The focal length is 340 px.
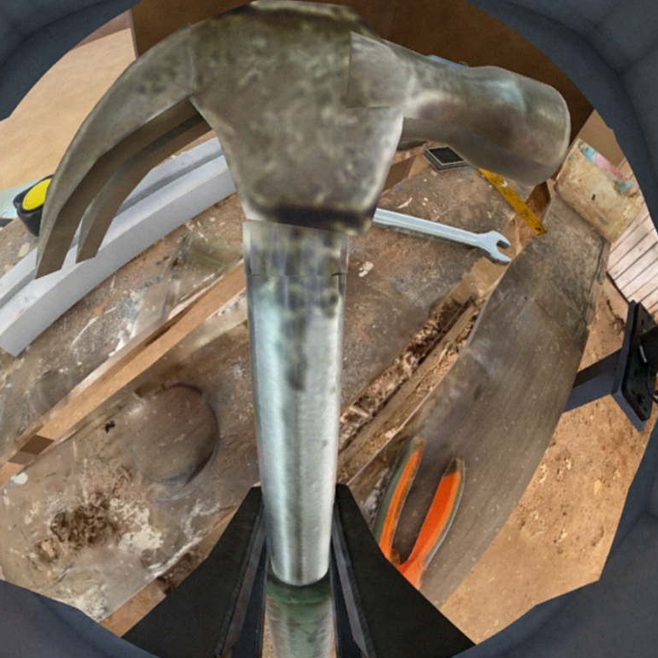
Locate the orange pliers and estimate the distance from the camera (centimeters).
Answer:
(430, 535), 22.3 centimeters

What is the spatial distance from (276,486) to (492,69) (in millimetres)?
103

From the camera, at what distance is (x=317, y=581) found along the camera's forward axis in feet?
0.286

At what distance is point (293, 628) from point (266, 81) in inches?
5.89

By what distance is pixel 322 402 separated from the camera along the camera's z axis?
0.220ft

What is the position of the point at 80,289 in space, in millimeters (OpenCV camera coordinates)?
(-242, -38, 267)

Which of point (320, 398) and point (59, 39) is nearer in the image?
point (59, 39)

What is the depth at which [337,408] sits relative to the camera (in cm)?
7.2

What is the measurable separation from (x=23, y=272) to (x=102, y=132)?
32.4cm

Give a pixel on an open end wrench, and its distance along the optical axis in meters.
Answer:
(464, 238), 0.377 meters

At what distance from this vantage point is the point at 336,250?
6.1 cm

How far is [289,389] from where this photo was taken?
0.064 meters

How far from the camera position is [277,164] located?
0.167 feet

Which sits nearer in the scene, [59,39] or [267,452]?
[59,39]

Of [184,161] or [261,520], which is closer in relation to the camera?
[261,520]

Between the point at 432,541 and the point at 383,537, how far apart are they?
1.64 inches

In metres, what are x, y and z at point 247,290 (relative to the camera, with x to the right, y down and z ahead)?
(-0.016, -0.008, 0.065)

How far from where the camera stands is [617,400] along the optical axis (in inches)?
12.58

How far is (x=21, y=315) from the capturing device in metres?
0.218

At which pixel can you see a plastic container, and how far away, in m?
[588, 186], 0.437 m
